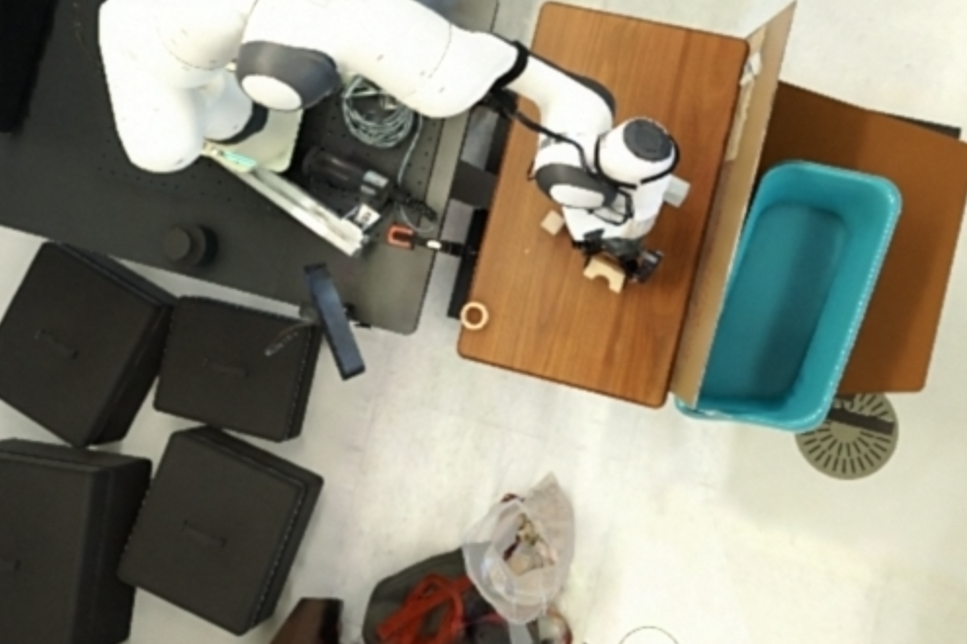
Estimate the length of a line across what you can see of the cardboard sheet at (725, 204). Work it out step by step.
Physical size ≈ 60.1 cm
Edge pixels: (679, 397), (771, 17)
Size in the image = sqrt((771 - 679)^2 + (397 - 17)^2) = 391 px
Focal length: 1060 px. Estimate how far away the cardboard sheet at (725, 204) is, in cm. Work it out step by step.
Distance = focal length * physical size / size in the image = 1060 * 60.1 / 391 = 162.9 cm
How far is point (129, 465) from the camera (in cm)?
248.4
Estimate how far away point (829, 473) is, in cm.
230.8
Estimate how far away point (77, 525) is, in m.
2.327
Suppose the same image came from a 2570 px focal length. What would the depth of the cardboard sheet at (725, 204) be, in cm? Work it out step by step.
Distance = focal length * physical size / size in the image = 2570 * 60.1 / 391 = 395.0 cm
